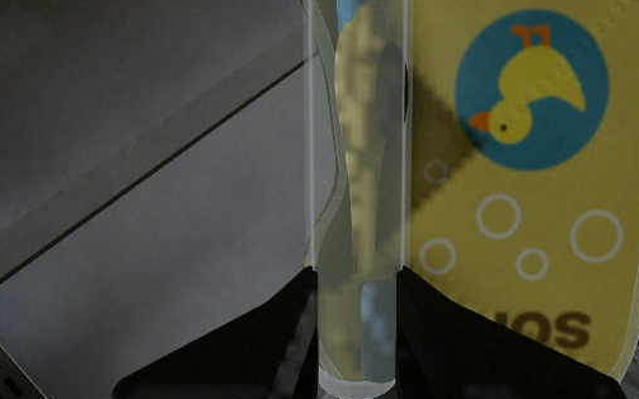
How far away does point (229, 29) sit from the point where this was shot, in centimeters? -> 63.4cm.
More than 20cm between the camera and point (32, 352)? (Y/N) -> Y.
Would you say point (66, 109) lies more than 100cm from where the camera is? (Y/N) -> N.
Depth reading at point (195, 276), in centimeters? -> 48.7cm.
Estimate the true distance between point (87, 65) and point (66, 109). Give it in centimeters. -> 5.2cm.
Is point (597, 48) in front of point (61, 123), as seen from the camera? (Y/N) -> Y.
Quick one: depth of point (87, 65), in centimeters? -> 60.1cm.
